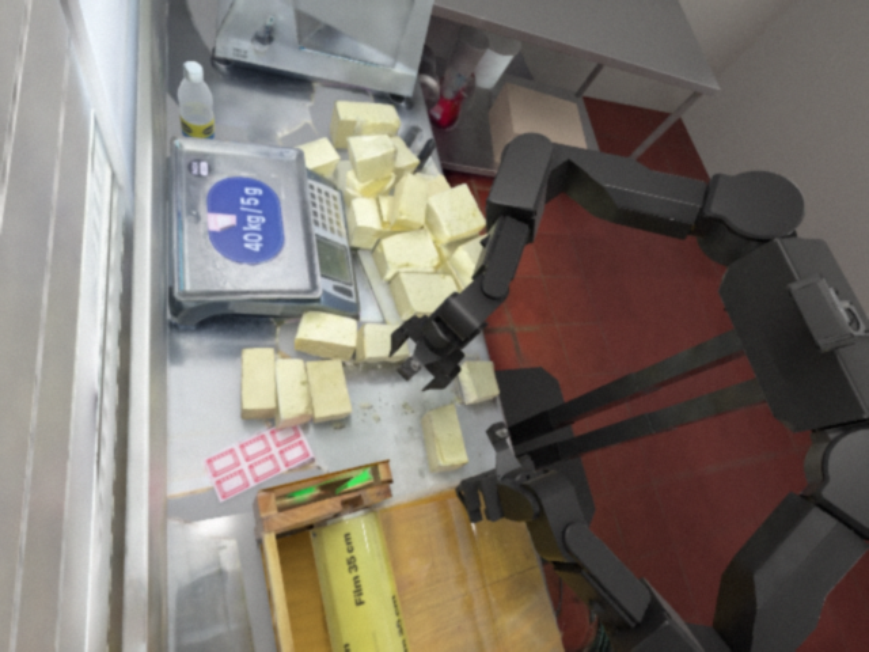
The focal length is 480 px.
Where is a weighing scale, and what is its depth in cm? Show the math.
Location: (232, 201)
Endpoints: (171, 219), (311, 215)
Apparent size = √((311 − 171)² + (219 − 215)²) = 140 px
Physical size ≈ 24.4 cm
Distance from the camera = focal length × physical size / apparent size = 480 × 24.4 / 140 = 83.7 cm
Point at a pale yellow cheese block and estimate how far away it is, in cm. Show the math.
Location: (298, 389)
Endpoints: (293, 358), (293, 426)
Apparent size = 426 − 358 = 68 px
Physical size ≈ 12.2 cm
Distance from the camera = focal length × physical size / apparent size = 480 × 12.2 / 68 = 86.1 cm
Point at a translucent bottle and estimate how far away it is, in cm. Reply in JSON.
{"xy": [196, 110], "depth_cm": 92.1}
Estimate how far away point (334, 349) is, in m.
0.93
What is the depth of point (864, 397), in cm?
60.4
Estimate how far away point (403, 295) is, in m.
1.01
